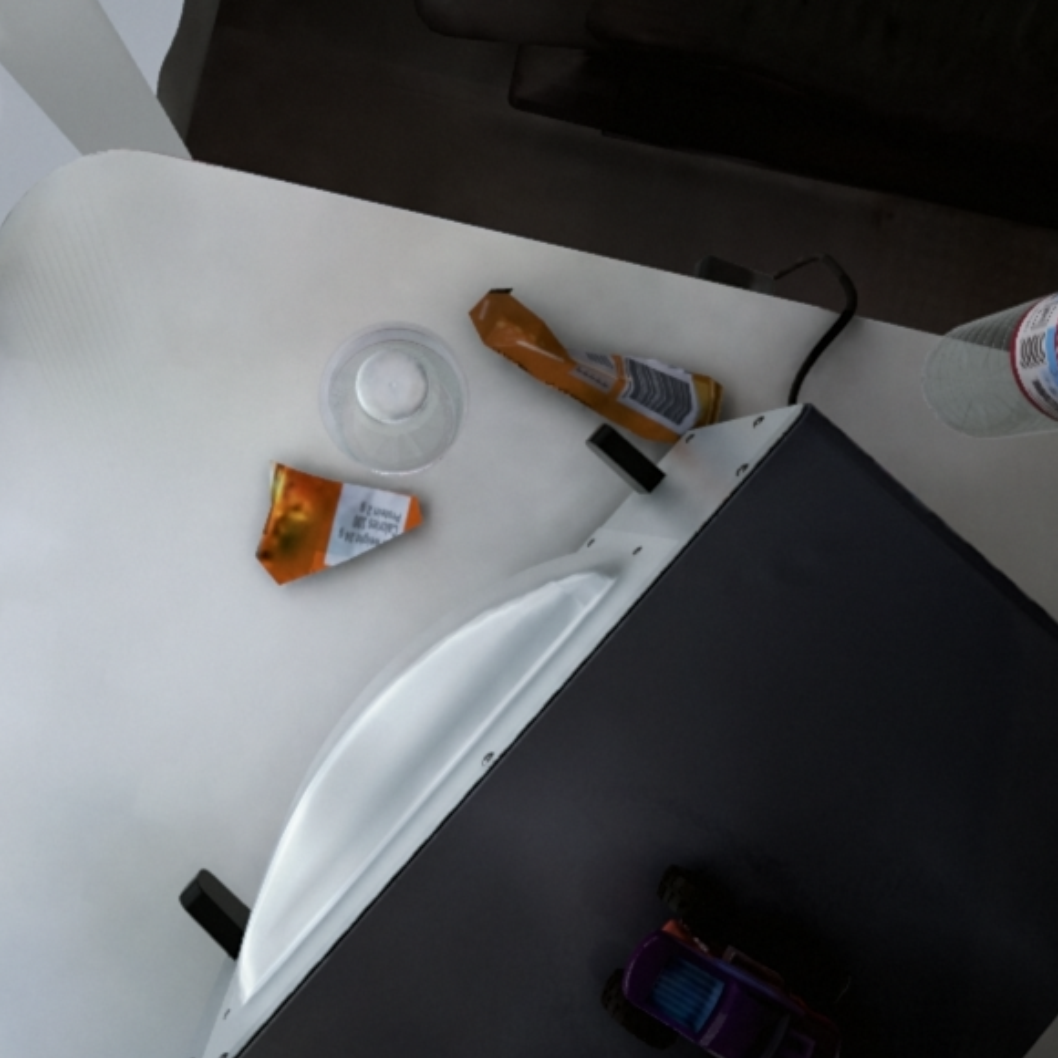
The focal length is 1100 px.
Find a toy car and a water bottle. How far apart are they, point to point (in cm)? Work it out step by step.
Toy car: at (763, 1040), depth ~ 33.2 cm
Water bottle: at (1026, 367), depth ~ 49.8 cm
Gap across the image ~ 27.1 cm
Depth gap = 49.8 - 33.2 = 16.6 cm
Distance = sqrt(gap across the image**2 + depth gap**2) = sqrt(27.1**2 + 16.6**2) = 31.8 cm
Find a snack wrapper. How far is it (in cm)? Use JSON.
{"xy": [363, 520], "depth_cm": 59.4}
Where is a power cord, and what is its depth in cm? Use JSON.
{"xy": [838, 327], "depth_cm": 59.8}
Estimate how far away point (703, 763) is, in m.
0.389
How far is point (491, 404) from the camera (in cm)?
60.8
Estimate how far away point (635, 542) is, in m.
0.471
